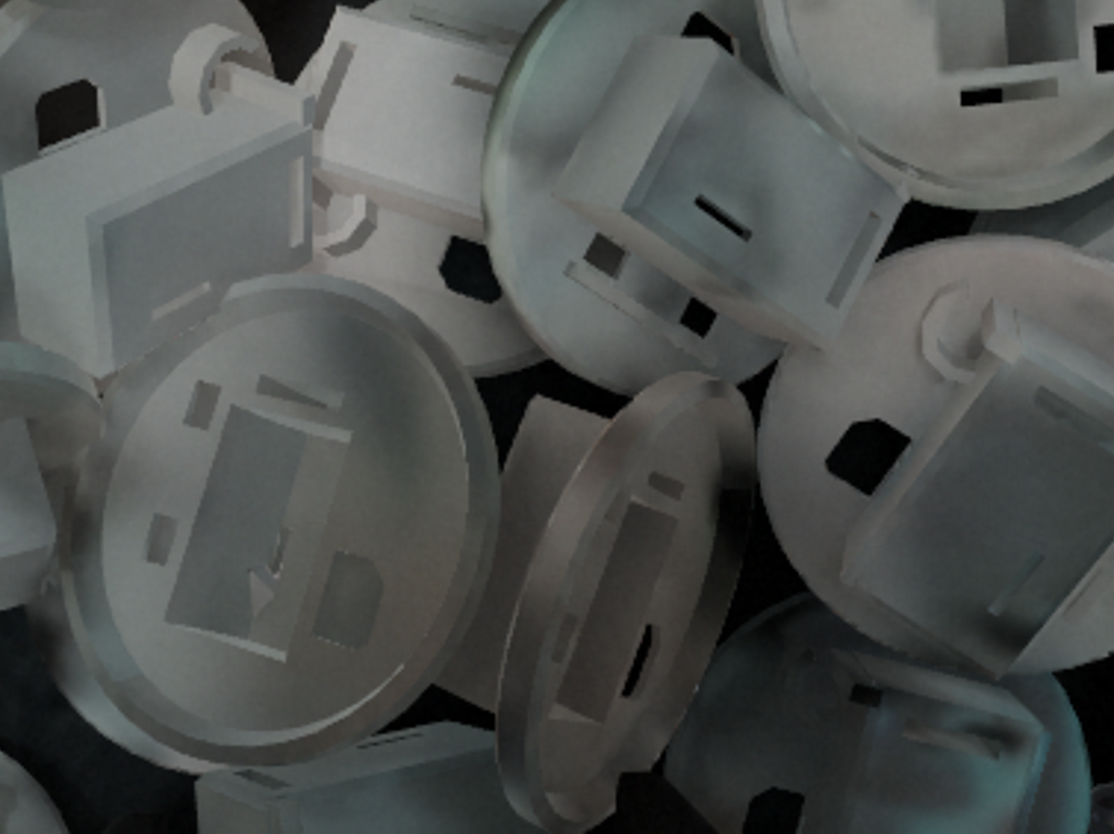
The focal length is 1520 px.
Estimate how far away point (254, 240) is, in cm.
10.9
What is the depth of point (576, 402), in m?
0.122
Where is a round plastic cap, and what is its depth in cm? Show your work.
Location: (699, 119)
Edge pixels: (502, 291), (792, 105)
Size in pixels = √((792 − 502)² + (291 − 105)²) = 345 px
Physical size ≈ 2.3 cm
Distance = focal length × physical size / size in pixels = 1520 × 2.3 / 345 = 10.1 cm
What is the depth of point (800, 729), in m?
0.119
